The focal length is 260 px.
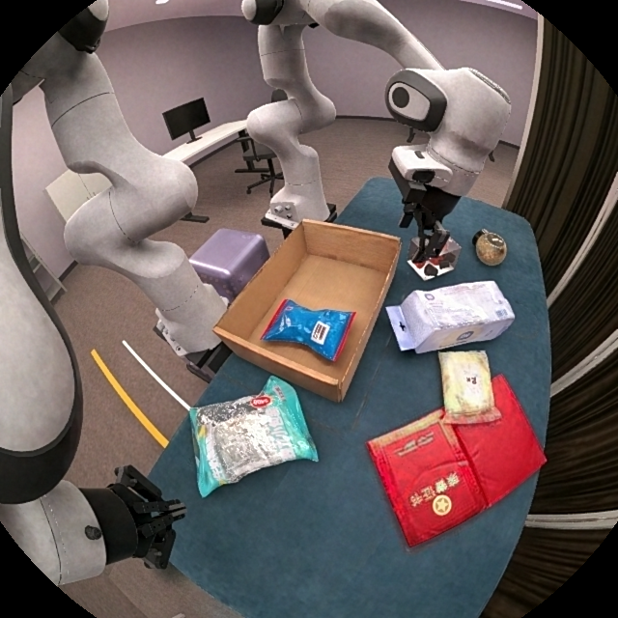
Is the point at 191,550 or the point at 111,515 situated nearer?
the point at 111,515

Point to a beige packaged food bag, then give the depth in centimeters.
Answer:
(461, 375), 41.3 centimeters

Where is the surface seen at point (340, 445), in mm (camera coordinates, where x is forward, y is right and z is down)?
(405, 55, 238)

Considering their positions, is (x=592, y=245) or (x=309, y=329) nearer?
(x=309, y=329)

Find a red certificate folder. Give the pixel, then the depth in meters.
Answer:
(471, 475), 0.319 meters

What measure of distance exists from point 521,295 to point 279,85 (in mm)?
824

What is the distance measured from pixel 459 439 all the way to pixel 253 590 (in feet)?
1.494

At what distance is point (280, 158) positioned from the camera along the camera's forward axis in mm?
634

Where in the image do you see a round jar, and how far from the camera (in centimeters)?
[487, 247], 57.1 centimeters

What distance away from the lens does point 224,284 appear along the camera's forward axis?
2.317 feet

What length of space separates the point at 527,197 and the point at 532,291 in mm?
674

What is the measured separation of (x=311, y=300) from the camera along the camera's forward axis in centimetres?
60.9

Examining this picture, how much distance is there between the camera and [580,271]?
64.5 cm

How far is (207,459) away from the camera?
37.3 cm

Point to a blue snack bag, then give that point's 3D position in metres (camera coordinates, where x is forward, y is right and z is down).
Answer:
[335,325], at (0.493, 0.051, 0.032)

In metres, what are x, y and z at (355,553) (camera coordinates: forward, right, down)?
(0.279, 0.076, 0.395)

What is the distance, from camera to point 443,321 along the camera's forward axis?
399 mm

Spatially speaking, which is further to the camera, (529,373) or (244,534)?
(529,373)

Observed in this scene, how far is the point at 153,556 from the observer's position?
14.1cm

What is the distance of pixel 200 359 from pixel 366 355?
1.170 ft

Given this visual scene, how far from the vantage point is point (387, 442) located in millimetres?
389
